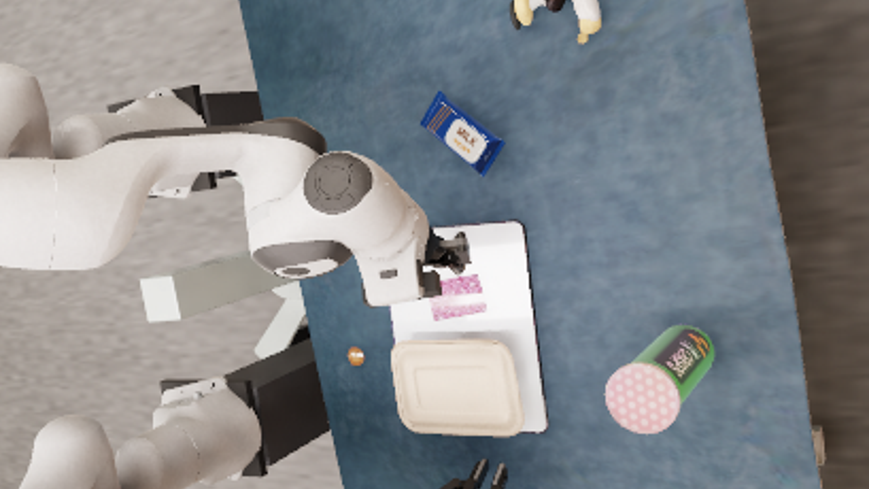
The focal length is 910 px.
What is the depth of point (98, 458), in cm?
128.1
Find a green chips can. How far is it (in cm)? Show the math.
Location: (674, 347)
Opposite edges: (657, 338), (702, 376)
Apparent size = √((702 - 657)² + (376 - 338)²) = 59 px
Actual size ≈ 6.7 cm
Distance = focal length · actual size / apparent size = 910 · 6.7 / 59 = 103.3 cm
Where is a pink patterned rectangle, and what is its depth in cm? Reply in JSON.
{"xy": [451, 302], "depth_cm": 130.8}
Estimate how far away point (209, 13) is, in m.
2.34
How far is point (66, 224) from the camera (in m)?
0.87
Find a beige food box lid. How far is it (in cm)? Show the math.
Location: (468, 394)
Opposite edges: (457, 342), (457, 433)
Apparent size = 433 - 342 = 91 px
Actual size ≈ 13.4 cm
Distance = focal length · actual size / apparent size = 910 · 13.4 / 91 = 134.0 cm
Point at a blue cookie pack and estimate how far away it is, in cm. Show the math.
Location: (481, 152)
Opposite edges: (428, 108), (494, 160)
Apparent size = √((494 - 428)² + (160 - 108)²) = 84 px
Actual size ≈ 12.0 cm
Distance = focal length · actual size / apparent size = 910 · 12.0 / 84 = 130.0 cm
